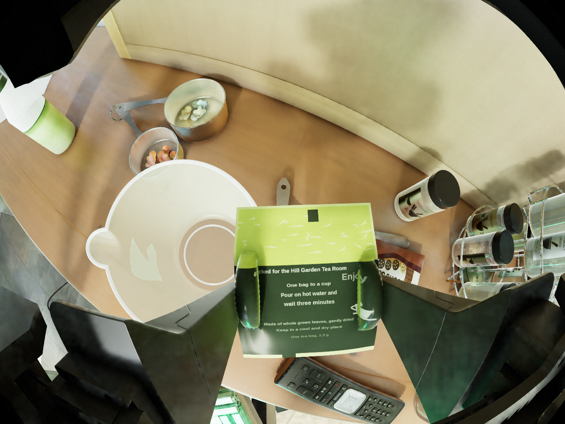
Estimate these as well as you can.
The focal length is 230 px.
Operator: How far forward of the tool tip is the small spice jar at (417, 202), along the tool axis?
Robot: Roughly 14.3 cm.
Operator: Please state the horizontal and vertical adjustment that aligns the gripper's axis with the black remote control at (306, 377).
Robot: Move 1.7 cm right and 17.0 cm down.
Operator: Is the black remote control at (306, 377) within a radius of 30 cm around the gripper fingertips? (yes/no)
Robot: yes
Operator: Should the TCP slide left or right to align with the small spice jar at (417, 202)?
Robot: Right, I think.
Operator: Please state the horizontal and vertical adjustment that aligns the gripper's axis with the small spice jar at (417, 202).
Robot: The gripper should go 14.7 cm right and 2.5 cm up.
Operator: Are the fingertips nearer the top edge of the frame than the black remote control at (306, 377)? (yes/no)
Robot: Yes.
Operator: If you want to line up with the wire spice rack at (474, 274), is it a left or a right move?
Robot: Pretty sure it's right.
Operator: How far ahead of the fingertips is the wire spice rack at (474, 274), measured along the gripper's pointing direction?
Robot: About 15.7 cm, forward only.
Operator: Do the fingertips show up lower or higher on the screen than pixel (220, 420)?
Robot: The fingertips are higher in the photo.
